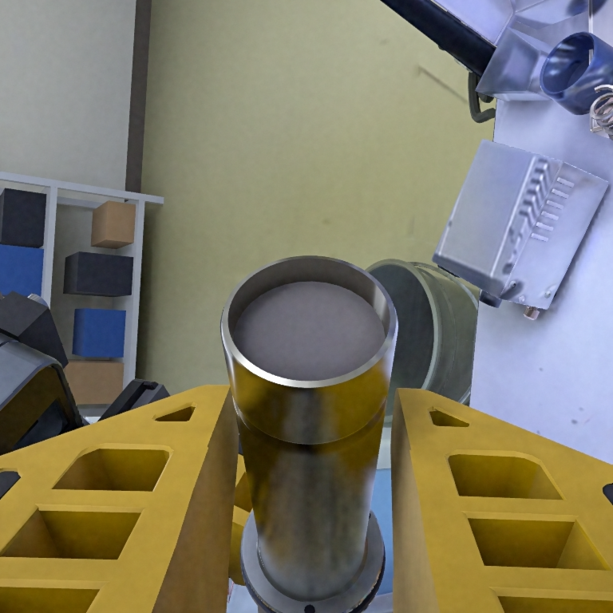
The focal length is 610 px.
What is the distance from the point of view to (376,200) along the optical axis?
1.678 metres

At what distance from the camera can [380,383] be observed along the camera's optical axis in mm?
71

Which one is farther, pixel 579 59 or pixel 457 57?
pixel 457 57

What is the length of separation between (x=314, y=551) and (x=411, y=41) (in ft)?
5.521

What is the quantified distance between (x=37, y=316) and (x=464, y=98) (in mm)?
1416

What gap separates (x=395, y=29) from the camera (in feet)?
5.420

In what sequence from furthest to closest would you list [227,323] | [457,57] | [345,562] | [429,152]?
1. [429,152]
2. [457,57]
3. [345,562]
4. [227,323]

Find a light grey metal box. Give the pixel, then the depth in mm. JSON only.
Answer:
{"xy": [520, 211], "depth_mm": 295}

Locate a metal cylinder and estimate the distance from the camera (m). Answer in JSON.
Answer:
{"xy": [301, 331], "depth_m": 0.075}

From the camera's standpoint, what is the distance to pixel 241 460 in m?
0.191

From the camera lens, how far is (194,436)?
76mm

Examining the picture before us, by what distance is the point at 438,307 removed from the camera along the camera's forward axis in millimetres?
1049

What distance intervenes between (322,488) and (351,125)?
5.944 ft

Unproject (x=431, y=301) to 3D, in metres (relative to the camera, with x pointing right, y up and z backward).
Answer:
(0.214, 0.009, -1.053)

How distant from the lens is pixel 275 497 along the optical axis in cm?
8.7

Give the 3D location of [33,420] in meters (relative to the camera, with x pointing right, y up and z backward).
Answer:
(-0.066, -0.028, -0.150)

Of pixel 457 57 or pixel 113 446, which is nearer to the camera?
pixel 113 446

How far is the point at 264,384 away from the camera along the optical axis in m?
0.066

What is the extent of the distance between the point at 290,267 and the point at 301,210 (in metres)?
1.967
